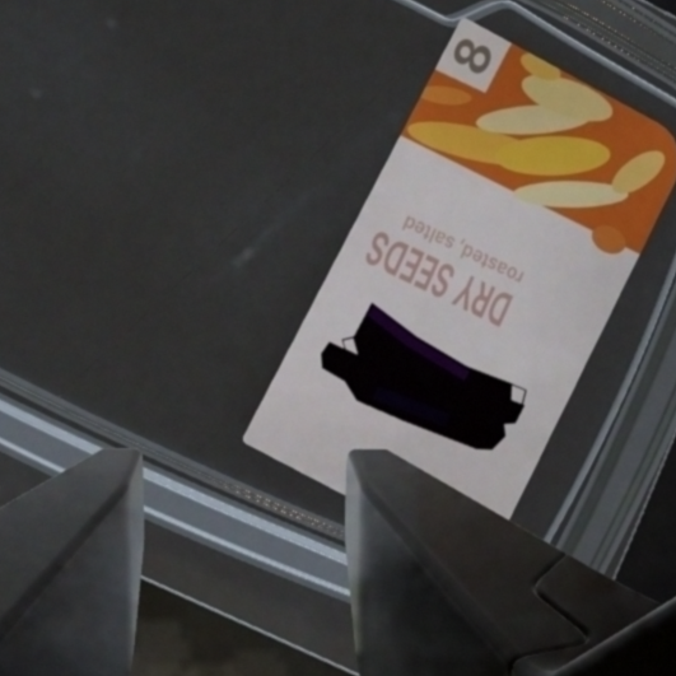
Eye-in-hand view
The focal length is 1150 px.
How far into the scene is point column 344, row 281, counting from the camera? (Unit: centimeters) 21.0 cm
aim check on point column 344, row 281, tolerance 0.8 cm no
How far should the hand move laterally to line up with point column 339, row 289? (Unit: centimeters) 1.7 cm right
point column 448, row 126 relative to the jaws, all three axes please
(Unit: centimeters) 3.8 cm right, 2.4 cm up and 10.3 cm forward
how far do the fingers have to go forward to get to point column 339, row 289
(Unit: centimeters) 9.3 cm
